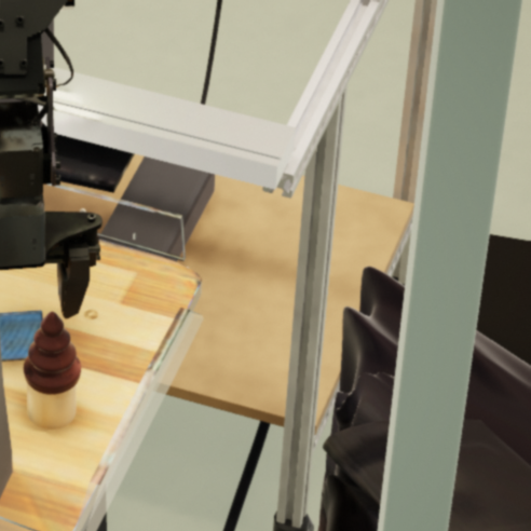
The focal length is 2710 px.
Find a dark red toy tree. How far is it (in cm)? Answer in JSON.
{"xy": [50, 373], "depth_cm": 154.2}
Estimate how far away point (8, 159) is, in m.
1.490
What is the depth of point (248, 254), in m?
2.224
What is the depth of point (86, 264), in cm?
157.2
